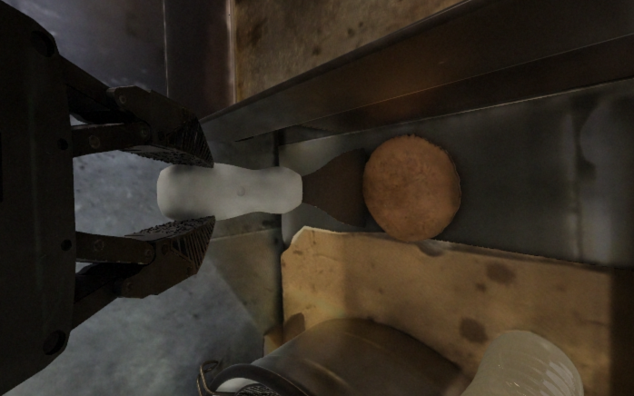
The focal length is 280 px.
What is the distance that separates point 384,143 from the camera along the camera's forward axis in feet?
1.076

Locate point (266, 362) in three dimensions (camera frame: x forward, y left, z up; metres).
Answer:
(0.308, 0.057, -0.185)

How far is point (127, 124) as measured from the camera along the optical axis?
10.3 centimetres

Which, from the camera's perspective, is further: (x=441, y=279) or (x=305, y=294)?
(x=305, y=294)

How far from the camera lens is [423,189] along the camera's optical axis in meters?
0.299

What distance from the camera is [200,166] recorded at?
7.08 inches

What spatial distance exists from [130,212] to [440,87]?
14.21 inches

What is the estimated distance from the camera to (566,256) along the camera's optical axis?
0.231m

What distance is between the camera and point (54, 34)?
0.284 meters

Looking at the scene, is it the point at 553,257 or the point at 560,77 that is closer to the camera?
the point at 560,77

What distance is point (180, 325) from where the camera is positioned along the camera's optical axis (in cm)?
37.6

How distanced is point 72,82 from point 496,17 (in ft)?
0.419

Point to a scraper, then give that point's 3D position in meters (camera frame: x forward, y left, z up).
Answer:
(176, 191), at (0.167, 0.087, 0.004)

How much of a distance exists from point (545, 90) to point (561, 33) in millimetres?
180

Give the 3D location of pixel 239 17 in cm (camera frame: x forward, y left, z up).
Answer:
(25.7, 7.4, 17.0)

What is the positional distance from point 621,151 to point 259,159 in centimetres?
41.3

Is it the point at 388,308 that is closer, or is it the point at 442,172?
the point at 442,172

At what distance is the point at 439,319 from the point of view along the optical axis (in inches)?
11.82
